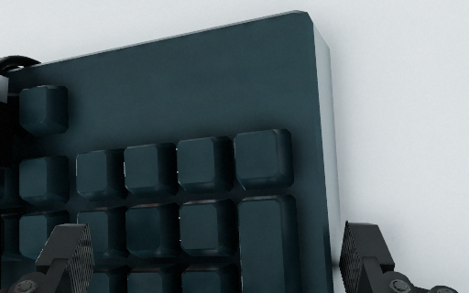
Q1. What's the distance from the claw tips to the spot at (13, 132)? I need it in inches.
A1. My estimate: 3.3 in.

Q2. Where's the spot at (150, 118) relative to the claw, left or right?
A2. The spot at (150, 118)? left.

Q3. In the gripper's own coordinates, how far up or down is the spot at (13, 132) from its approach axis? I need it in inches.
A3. It's 0.5 in up.

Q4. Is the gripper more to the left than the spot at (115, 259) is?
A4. no

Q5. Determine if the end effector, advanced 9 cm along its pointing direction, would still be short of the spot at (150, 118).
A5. no

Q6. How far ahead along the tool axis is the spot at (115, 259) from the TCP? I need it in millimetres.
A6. Roughly 13 mm.

